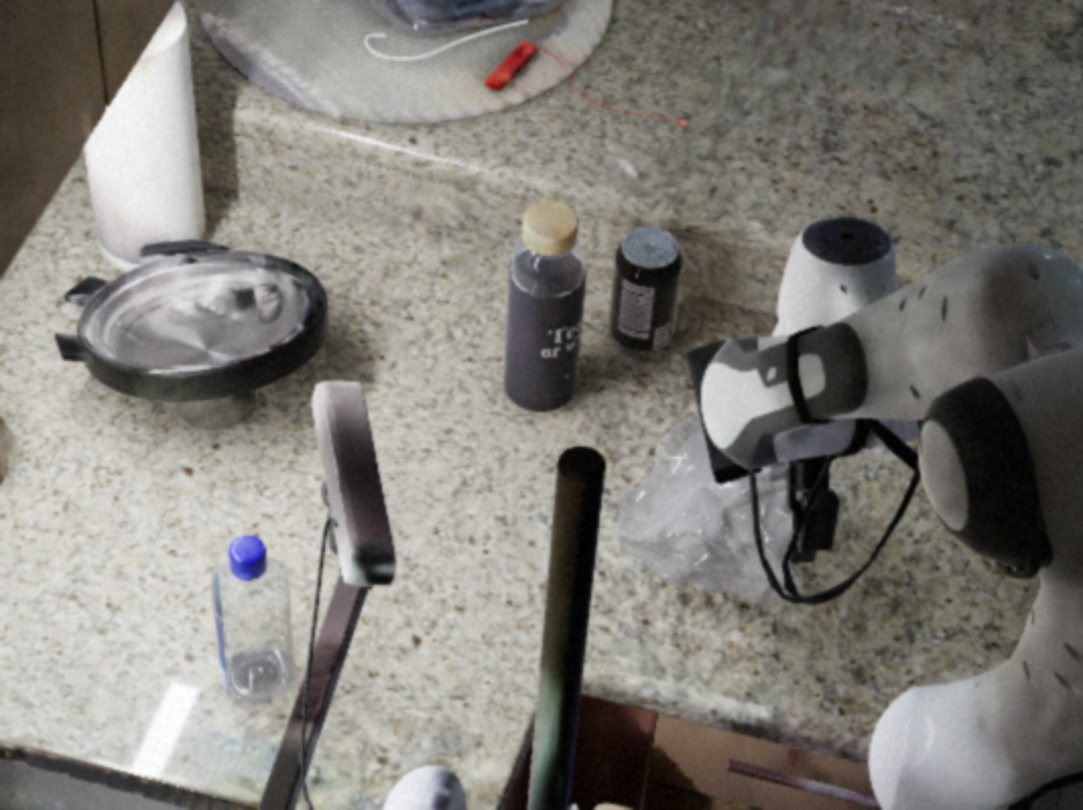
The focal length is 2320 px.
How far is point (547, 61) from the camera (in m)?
2.388
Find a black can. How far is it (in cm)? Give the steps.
Position in the image: (639, 271)
Edge pixels: (639, 351), (651, 227)
Size in pixels = sqrt((651 - 639)**2 + (351 - 227)**2) = 125 px
True size ~ 12.5 cm
Distance from the camera = focal length * true size / size in pixels = 2320 * 12.5 / 125 = 232.0 cm
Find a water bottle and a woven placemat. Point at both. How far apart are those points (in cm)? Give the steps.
Water bottle: at (267, 670), depth ~ 196.1 cm
Woven placemat: at (297, 51), depth ~ 236.8 cm
Offset across the image ~ 58.6 cm
Depth offset = 236.8 - 196.1 = 40.7 cm
Distance = sqrt(offset across the image**2 + depth offset**2) = sqrt(58.6**2 + 40.7**2) = 71.3 cm
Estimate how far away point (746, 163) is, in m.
2.320
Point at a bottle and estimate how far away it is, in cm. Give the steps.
Position in the image: (533, 331)
Edge pixels: (506, 322), (580, 327)
Size in pixels = sqrt((580 - 506)**2 + (327 - 322)**2) = 74 px
True size ~ 7.0 cm
Distance from the camera = focal length * true size / size in pixels = 2320 * 7.0 / 74 = 219.5 cm
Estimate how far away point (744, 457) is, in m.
1.750
